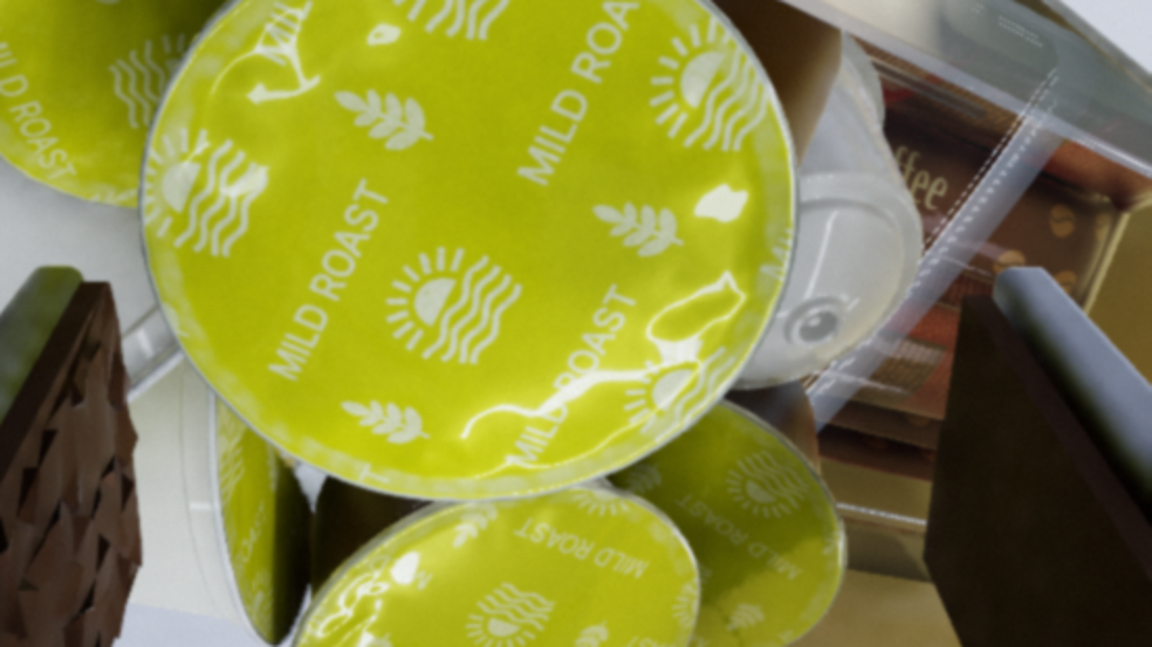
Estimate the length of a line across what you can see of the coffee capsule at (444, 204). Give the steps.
True size ≈ 5.3 cm
Opposite edges: (137, 204), (799, 204)
Size in the image = 799 − 137 = 662 px
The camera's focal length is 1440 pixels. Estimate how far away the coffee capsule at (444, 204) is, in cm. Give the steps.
Distance = focal length × true size / size in the image = 1440 × 5.3 / 662 = 11.5 cm
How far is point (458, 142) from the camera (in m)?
0.110
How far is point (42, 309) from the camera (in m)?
0.101
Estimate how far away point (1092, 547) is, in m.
0.084
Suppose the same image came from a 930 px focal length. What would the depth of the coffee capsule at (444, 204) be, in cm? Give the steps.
Distance = focal length × true size / size in the image = 930 × 5.3 / 662 = 7.4 cm
